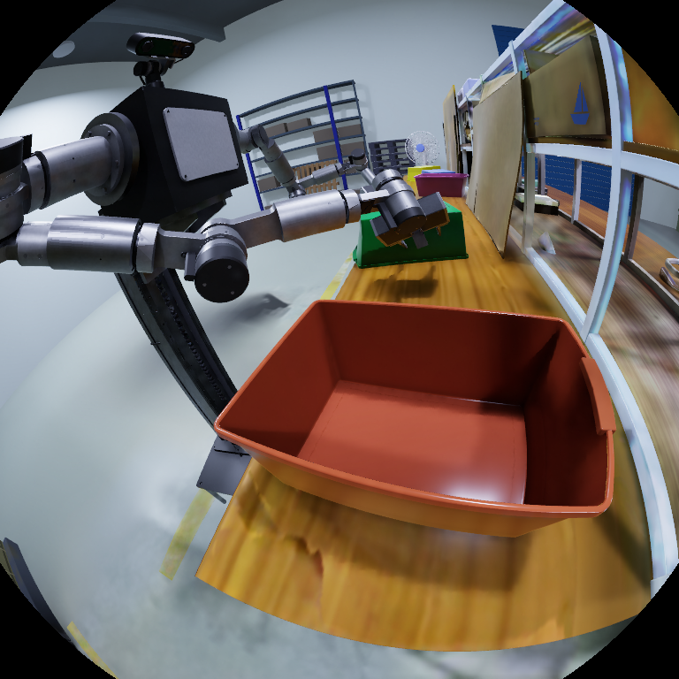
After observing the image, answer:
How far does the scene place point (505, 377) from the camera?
0.314 m

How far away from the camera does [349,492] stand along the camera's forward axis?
217mm

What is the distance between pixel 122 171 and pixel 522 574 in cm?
69.6

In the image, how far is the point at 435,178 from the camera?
1426 millimetres

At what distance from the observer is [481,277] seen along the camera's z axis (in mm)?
621

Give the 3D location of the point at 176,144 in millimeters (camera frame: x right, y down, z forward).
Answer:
(-260, -311, 317)

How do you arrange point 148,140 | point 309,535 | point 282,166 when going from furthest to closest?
point 282,166, point 148,140, point 309,535

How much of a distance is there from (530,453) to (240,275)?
39.3 centimetres

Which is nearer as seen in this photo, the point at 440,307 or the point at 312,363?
the point at 440,307

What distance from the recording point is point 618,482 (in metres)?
0.186

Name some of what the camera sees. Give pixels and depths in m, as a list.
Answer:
- tall cardboard sheet [456, 137]: 1.460 m
- pink plastic bin [435, 184]: 1.454 m
- red plastic bin [394, 379]: 0.390 m

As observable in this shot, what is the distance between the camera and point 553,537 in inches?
7.07

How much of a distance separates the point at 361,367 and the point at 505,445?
227 mm

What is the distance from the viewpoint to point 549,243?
684mm

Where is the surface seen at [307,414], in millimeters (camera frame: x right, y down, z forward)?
(-42, 98, 358)

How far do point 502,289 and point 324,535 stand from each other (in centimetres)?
59.5

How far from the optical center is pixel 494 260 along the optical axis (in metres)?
0.686

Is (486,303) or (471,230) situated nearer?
(486,303)
